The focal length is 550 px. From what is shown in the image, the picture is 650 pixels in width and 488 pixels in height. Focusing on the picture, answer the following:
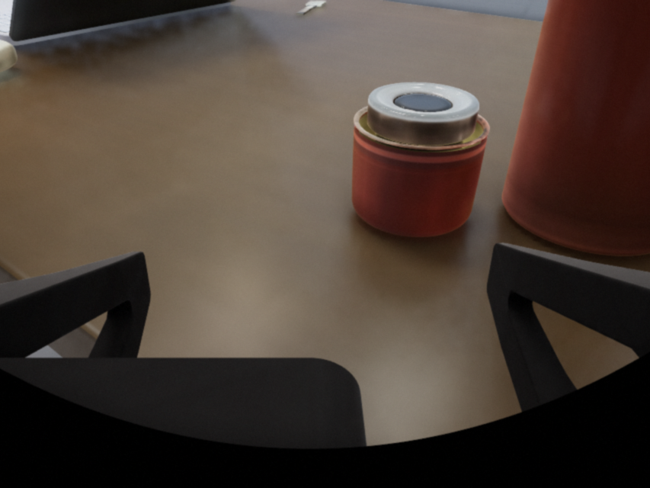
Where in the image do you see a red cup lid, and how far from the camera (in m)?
(414,197), 0.250 m

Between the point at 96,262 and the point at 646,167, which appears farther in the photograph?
the point at 646,167

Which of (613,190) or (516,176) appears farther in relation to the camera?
(516,176)

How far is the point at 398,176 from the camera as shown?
246 millimetres

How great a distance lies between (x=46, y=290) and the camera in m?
0.090

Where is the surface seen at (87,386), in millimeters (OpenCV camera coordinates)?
(-26, 15, 58)

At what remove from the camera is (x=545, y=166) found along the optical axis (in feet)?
0.821

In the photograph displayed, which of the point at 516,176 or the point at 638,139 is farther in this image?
the point at 516,176

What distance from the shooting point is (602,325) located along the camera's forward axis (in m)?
0.091

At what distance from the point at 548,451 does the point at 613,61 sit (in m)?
0.236

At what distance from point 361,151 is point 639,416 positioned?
24.4 centimetres

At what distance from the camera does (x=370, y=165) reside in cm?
25.3

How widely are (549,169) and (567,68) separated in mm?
44

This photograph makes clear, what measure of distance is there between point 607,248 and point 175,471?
0.268 meters

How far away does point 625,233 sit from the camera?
0.245m

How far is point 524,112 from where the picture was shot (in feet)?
0.861

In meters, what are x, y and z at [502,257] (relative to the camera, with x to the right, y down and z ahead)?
(0.043, 0.003, 0.132)

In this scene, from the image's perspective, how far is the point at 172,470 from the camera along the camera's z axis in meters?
0.017
